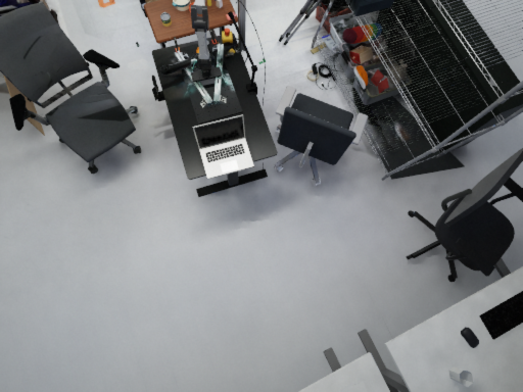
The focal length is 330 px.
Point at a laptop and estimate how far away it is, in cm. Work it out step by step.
Location: (231, 156)
Opposite edges: (217, 120), (231, 173)
Size in the image = sqrt((231 - 217)^2 + (173 - 120)^2) = 55 px
Real size ≈ 33.9 cm
Depth = focal length * real size / size in the image = 330 * 33.9 / 55 = 203.4 cm
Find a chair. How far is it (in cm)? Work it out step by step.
Location: (33, 50)
Opposite edges: (11, 109), (119, 64)
Size in the image = sqrt((119 - 11)^2 + (109 - 64)^2) = 117 px
Real size ≈ 71.5 cm
Depth = focal length * real size / size in the image = 330 * 71.5 / 117 = 201.7 cm
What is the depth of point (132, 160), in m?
2.814
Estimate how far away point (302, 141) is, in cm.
214.9
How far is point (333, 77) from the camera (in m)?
3.055
